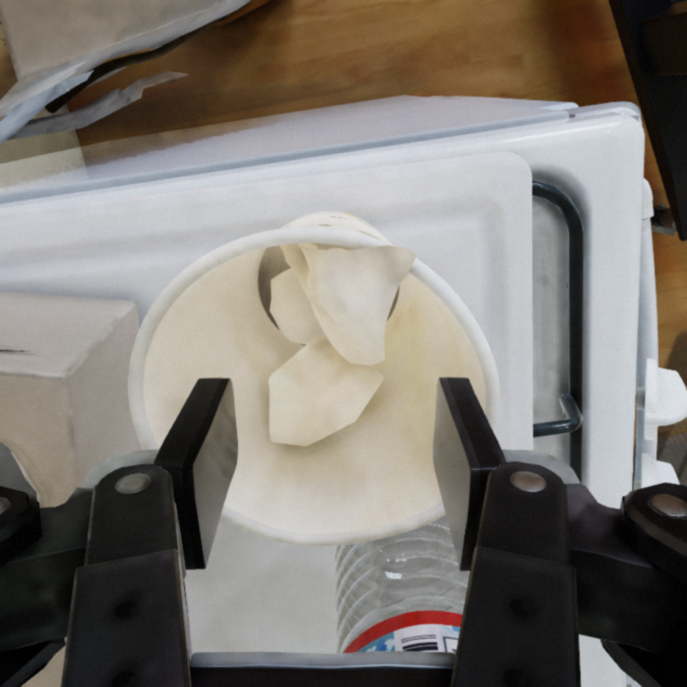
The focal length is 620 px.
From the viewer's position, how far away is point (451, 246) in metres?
0.251

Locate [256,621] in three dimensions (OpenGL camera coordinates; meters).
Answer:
(-0.046, -0.146, -0.326)

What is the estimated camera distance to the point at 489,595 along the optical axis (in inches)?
2.65

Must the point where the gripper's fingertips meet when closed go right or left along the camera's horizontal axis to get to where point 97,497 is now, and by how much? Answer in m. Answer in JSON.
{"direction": "left", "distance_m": 0.034}

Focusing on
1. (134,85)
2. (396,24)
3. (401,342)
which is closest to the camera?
(401,342)

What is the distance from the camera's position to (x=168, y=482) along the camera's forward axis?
9.4 cm

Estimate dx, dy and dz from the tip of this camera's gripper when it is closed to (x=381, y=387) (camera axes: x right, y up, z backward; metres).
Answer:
(0.016, 0.000, -0.082)

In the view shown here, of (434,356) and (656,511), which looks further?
(434,356)

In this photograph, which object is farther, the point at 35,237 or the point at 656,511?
the point at 35,237

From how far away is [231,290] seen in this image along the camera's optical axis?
0.211m

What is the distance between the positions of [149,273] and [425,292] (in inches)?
4.75

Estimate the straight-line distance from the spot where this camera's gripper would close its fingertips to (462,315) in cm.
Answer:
3.7

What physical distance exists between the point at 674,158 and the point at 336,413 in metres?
1.038

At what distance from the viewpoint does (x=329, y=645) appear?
332mm

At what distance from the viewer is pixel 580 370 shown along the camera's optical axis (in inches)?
12.43

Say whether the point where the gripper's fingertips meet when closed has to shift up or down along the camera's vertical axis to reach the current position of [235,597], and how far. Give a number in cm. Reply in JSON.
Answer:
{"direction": "down", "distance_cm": 11.5}

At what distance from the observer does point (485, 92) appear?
112.8cm

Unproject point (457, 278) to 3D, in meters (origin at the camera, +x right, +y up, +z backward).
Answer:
(0.047, 0.027, -0.256)

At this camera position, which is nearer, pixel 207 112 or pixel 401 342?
pixel 401 342

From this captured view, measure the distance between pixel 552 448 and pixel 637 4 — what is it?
0.879 meters

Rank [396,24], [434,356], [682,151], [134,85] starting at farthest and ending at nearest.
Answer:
[396,24] → [682,151] → [134,85] → [434,356]

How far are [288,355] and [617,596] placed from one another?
0.174 m

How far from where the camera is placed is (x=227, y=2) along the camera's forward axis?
1.634ft

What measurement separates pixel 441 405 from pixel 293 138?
1.026 ft

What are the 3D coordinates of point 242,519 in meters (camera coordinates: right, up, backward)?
(-0.027, -0.047, -0.165)

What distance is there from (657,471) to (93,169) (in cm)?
41.7

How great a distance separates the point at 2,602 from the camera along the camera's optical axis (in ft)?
0.282
